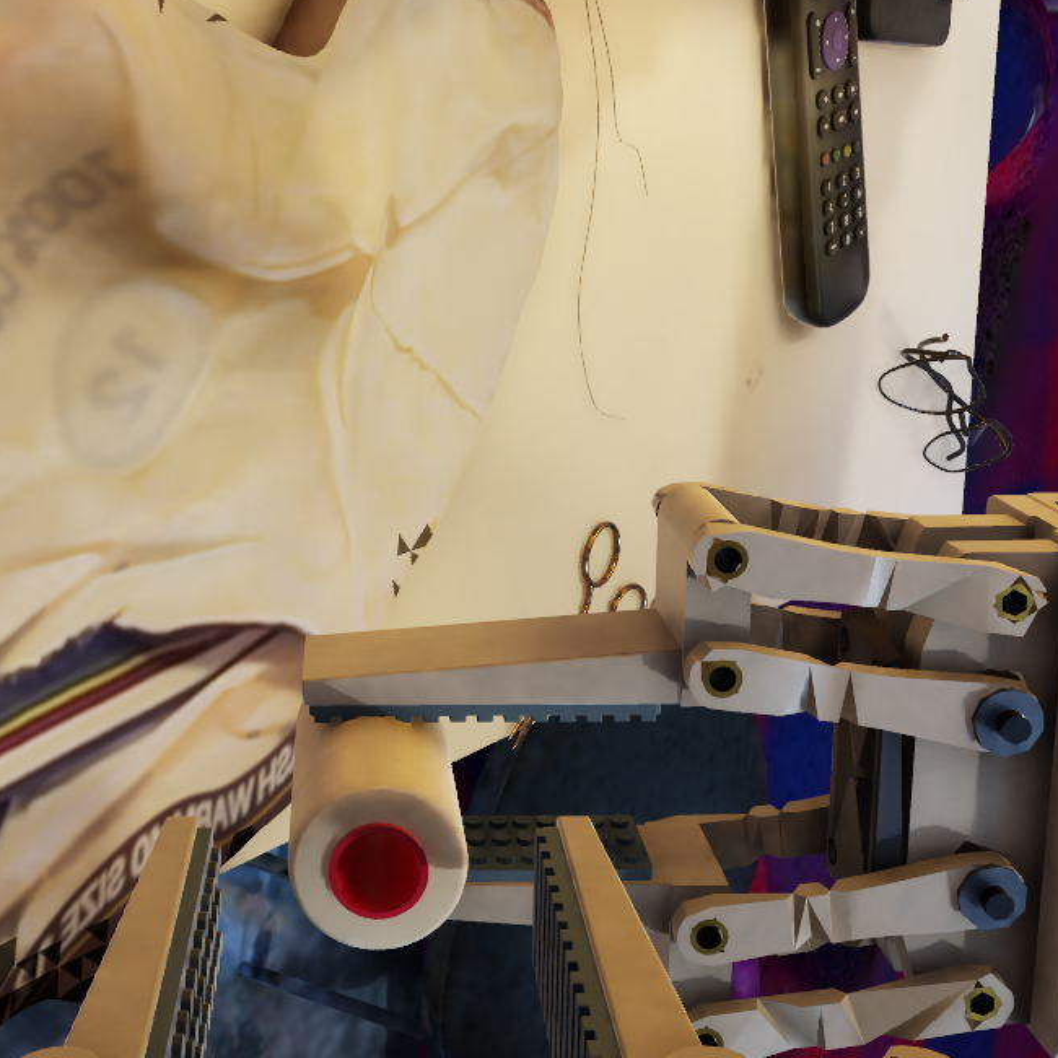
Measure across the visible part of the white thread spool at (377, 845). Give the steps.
Physical size ≈ 3.4 cm
Opposite edges: (371, 948), (386, 716)
Size in pixels = √((386 - 371)² + (948 - 716)²) = 232 px
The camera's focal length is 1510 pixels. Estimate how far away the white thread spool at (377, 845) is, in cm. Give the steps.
Depth = focal length · physical size / size in pixels = 1510 · 3.4 / 232 = 22.1 cm
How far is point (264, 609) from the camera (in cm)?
44.3
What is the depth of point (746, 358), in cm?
66.2
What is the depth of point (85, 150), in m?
0.36
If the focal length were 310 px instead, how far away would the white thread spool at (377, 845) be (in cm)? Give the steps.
Depth = focal length · physical size / size in pixels = 310 · 3.4 / 232 = 4.5 cm
